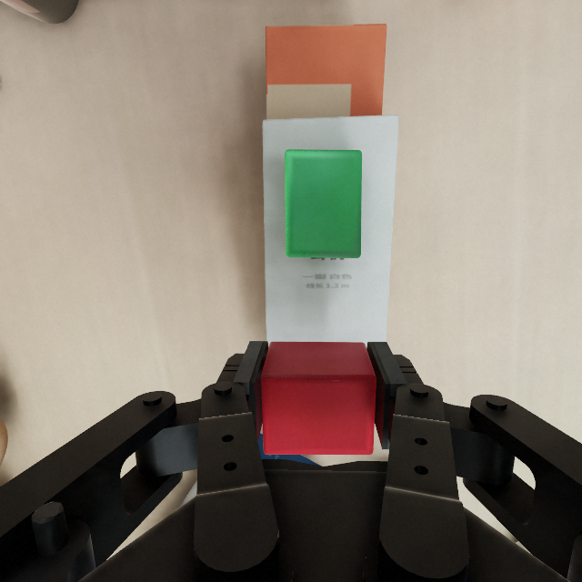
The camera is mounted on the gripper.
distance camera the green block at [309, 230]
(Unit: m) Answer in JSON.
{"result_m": 0.151}

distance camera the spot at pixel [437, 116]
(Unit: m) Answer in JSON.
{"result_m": 0.279}

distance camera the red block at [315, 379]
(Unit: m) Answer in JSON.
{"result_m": 0.135}

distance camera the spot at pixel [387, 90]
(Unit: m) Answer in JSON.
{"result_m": 0.276}

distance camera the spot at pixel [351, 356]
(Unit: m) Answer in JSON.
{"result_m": 0.150}

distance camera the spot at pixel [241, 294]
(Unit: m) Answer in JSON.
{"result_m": 0.319}

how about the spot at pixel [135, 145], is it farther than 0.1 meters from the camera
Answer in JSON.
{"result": true}

